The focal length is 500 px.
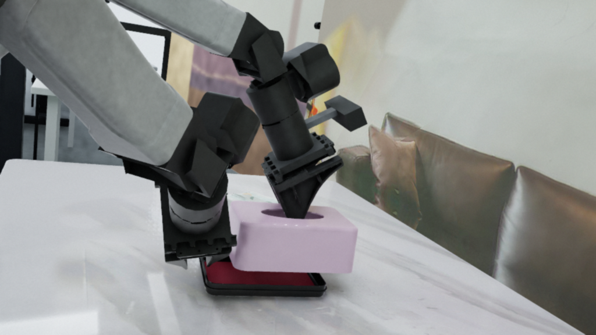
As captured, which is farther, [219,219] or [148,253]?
[148,253]

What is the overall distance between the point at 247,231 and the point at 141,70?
0.313m

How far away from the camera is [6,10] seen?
0.802 ft

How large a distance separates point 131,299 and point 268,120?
10.82 inches

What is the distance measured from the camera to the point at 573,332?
694 mm

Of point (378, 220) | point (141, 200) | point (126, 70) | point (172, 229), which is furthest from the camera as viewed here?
point (378, 220)

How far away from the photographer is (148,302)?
1.919 feet

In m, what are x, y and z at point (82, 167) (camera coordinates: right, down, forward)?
(-0.457, -0.001, 1.066)

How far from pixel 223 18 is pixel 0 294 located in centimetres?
39.4

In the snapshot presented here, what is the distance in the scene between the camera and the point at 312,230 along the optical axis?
641mm

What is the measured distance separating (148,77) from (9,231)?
0.490 metres

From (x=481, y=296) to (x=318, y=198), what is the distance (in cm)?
45.7

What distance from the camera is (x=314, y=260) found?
64.9cm

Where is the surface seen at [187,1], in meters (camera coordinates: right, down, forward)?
(-0.122, -0.184, 0.554)

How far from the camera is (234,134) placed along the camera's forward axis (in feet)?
1.631

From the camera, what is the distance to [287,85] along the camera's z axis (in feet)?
2.125

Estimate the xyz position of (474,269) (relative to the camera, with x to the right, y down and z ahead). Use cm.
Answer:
(30.5, 17.6, 86.5)

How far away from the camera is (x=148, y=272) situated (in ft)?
2.157

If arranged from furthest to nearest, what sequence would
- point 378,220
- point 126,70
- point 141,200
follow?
point 378,220 → point 141,200 → point 126,70

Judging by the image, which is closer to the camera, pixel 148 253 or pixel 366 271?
pixel 148 253

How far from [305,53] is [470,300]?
43.2 cm

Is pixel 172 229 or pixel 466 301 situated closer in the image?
pixel 172 229

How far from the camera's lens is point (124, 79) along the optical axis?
1.086 ft
